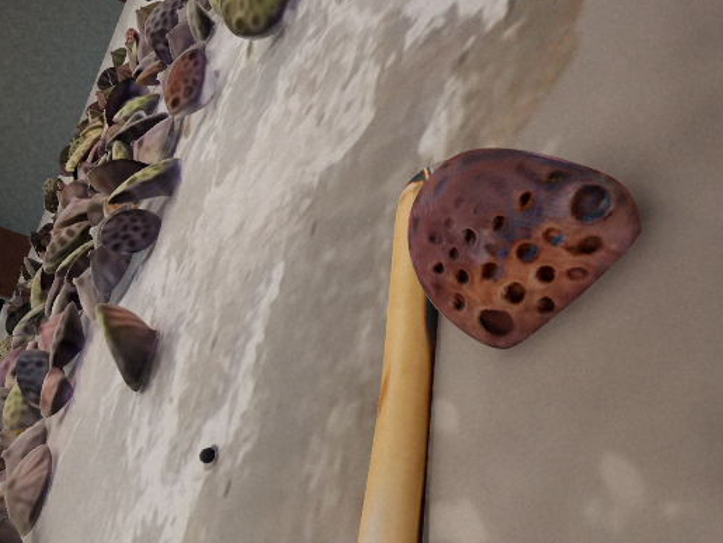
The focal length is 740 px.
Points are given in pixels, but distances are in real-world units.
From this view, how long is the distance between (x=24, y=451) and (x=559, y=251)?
1.182 meters

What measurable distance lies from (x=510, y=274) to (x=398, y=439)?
98 mm

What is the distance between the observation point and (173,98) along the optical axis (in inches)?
39.57

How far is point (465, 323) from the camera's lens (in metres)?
0.279

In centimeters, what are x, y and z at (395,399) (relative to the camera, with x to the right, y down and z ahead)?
(1.5, 5.7, 32.6)

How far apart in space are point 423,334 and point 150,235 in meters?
0.739

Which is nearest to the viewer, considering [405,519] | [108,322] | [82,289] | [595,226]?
[595,226]

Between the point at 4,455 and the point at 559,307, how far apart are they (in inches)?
47.42

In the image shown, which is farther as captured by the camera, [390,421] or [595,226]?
[390,421]

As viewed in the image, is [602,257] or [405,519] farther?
[405,519]

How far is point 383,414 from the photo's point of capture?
32.9 centimetres

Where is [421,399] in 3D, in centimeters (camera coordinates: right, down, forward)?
(2.6, 5.5, 31.6)

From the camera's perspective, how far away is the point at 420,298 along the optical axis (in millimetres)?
342

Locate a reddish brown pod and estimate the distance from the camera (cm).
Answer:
(188, 84), 98.8 cm

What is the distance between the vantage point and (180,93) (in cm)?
99.6

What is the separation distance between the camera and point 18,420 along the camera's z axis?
50.91 inches

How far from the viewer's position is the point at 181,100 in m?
0.992

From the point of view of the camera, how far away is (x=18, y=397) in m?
1.304
